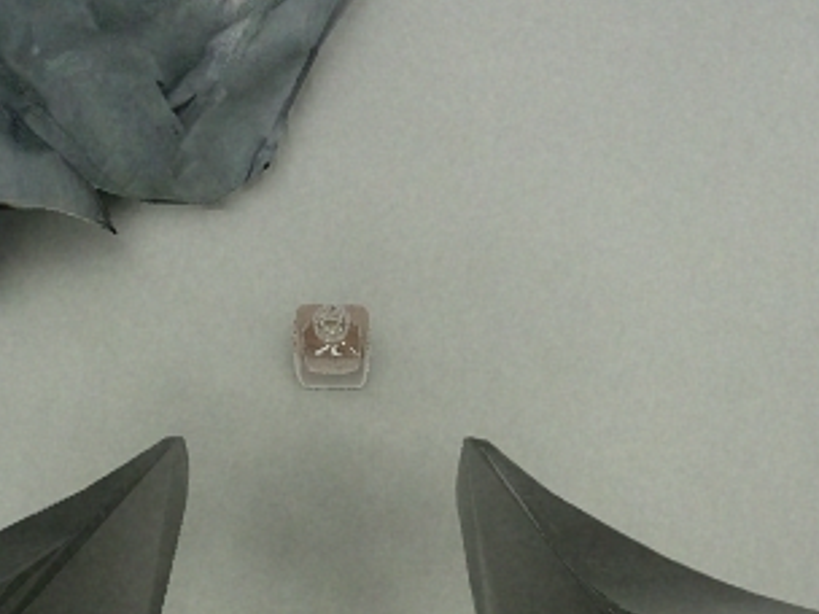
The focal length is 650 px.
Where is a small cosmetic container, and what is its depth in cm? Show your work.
Pixel: (324, 343)
Edge pixels: (294, 346), (369, 346)
Size in pixels = 369 - 294 = 75 px
Actual size ≈ 2.5 cm
Distance from the camera = focal length * actual size / size in pixels = 650 * 2.5 / 75 = 21.7 cm
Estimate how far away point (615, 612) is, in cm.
6.5
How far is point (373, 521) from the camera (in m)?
0.231
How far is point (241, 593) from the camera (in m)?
0.222
